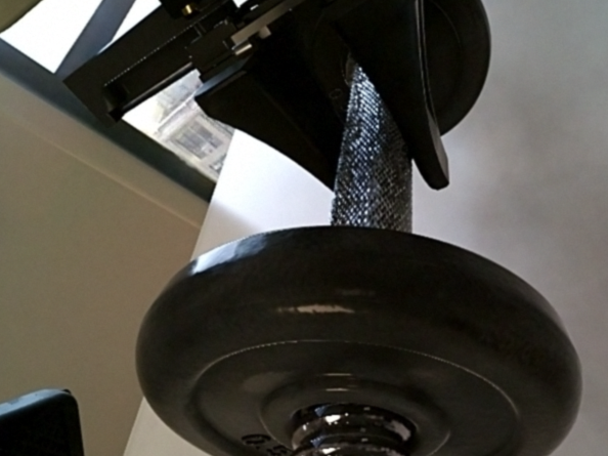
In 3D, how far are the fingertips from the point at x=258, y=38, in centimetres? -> 12.3 cm
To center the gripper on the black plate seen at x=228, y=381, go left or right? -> left
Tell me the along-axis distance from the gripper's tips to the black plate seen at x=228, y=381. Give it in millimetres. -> 12 mm
